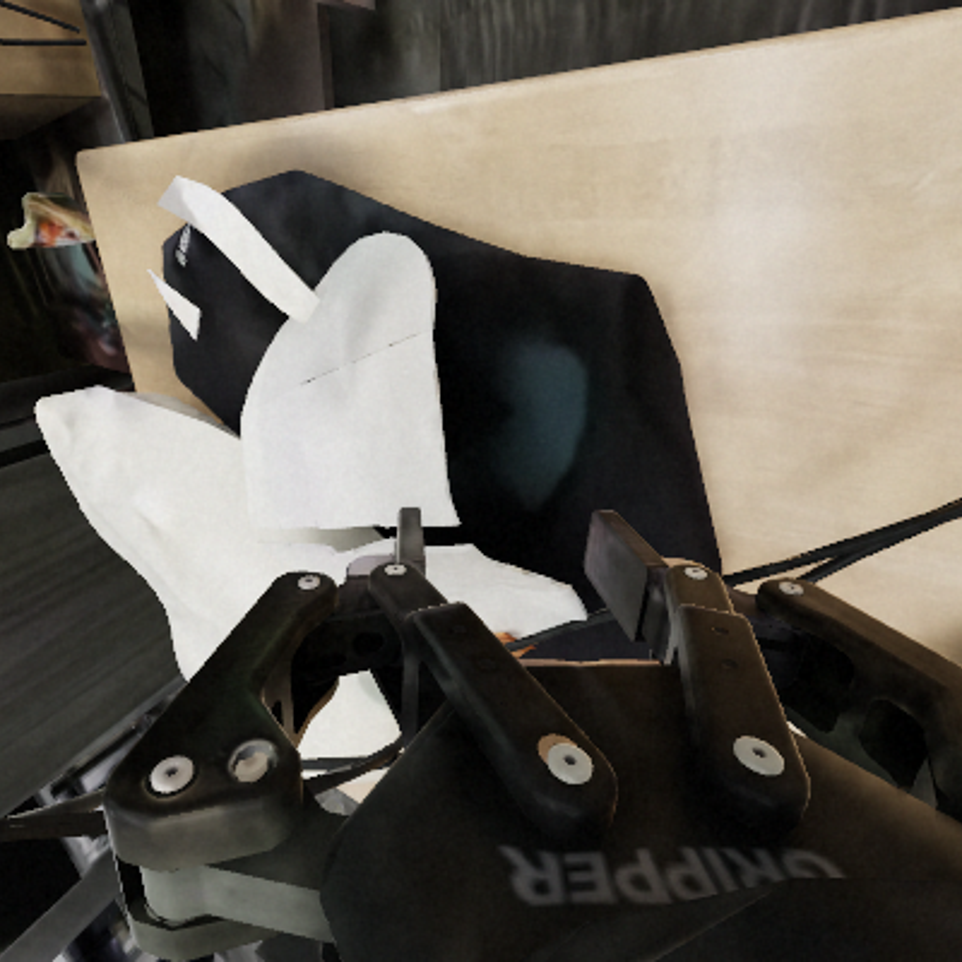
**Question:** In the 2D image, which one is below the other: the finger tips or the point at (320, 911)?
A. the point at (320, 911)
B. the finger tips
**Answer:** A.

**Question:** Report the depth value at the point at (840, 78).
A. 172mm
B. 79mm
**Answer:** A.

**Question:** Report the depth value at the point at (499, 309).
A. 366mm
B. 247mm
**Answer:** B.

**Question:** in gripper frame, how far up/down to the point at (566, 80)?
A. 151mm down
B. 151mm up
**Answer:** B.

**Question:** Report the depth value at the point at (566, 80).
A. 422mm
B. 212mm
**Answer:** B.

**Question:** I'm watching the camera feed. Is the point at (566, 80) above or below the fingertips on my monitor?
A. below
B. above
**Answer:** B.

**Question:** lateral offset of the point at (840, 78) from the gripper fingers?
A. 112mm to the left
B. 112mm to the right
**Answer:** B.

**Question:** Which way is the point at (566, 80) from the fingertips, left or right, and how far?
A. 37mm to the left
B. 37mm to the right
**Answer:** B.

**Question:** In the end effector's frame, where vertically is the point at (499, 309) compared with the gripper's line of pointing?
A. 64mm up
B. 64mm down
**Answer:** A.

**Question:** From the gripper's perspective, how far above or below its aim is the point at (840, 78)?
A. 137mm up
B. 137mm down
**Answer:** A.

